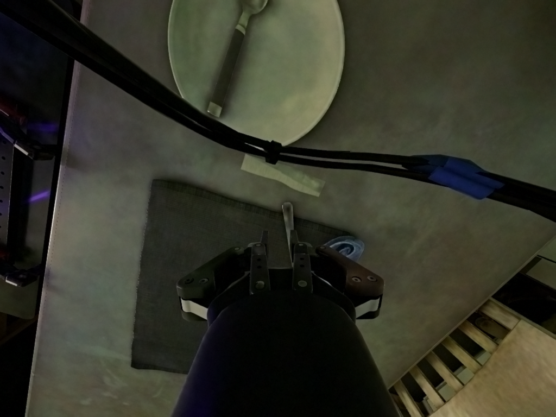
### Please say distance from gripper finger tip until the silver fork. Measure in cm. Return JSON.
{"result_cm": 7.6}

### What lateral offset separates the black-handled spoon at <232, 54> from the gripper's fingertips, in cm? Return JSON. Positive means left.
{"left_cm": 5.3}

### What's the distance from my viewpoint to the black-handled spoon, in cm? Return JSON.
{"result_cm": 19.8}

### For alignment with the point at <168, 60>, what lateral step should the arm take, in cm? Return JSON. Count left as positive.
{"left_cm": 13.9}

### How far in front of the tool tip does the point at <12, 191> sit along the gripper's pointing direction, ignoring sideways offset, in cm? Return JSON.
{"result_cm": 9.1}

